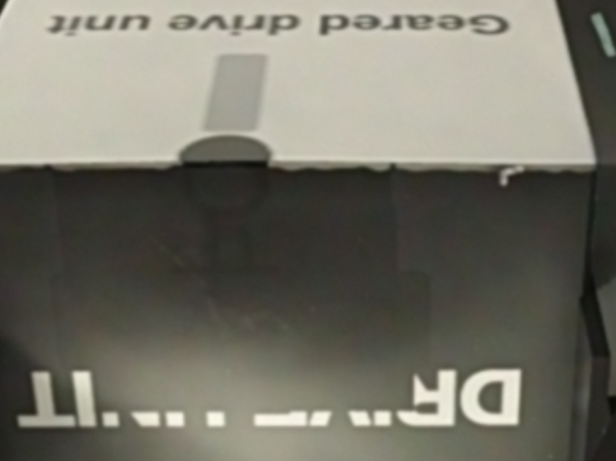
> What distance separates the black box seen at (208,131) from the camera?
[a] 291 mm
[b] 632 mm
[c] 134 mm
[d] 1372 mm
[c] 134 mm
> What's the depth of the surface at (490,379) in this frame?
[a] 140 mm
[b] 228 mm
[a] 140 mm
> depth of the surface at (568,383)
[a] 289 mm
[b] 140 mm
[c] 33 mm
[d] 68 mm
[b] 140 mm
